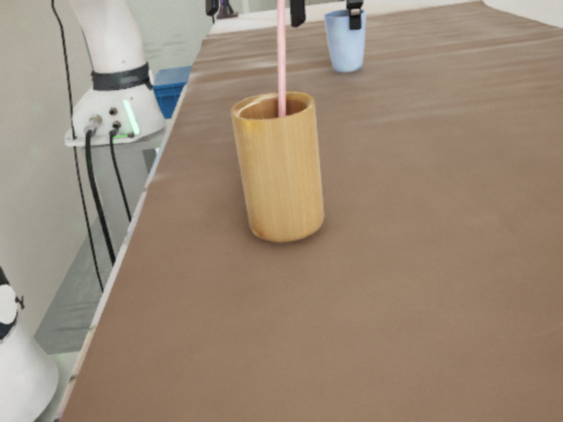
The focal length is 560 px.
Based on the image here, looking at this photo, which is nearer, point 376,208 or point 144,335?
point 144,335

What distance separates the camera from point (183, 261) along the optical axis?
0.552m

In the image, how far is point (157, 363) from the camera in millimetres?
428

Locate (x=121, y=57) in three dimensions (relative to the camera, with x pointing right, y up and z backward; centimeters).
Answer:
(-32.8, 31.4, -114.9)

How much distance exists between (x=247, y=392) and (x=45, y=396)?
25.2 cm

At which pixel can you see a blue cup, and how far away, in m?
(337, 35), 1.044 m

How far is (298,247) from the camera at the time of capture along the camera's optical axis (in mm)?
549

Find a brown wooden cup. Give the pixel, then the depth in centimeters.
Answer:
(291, 141), 50.7 centimeters

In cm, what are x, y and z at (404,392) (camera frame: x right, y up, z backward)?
(8.2, -12.2, -37.5)

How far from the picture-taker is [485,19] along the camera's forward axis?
53.63 inches

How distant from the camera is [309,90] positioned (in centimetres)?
100.8

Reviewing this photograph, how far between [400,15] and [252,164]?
1164 millimetres

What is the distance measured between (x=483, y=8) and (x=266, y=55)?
658mm

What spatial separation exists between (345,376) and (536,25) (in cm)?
113.4

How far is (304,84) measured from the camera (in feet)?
3.442

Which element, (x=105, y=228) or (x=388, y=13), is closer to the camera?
(x=105, y=228)

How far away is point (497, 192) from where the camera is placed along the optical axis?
60.0 centimetres

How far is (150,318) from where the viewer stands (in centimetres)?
47.8

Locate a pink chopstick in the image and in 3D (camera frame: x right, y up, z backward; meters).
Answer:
(282, 14), at (0.001, 0.195, -0.556)

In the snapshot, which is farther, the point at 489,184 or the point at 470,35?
the point at 470,35
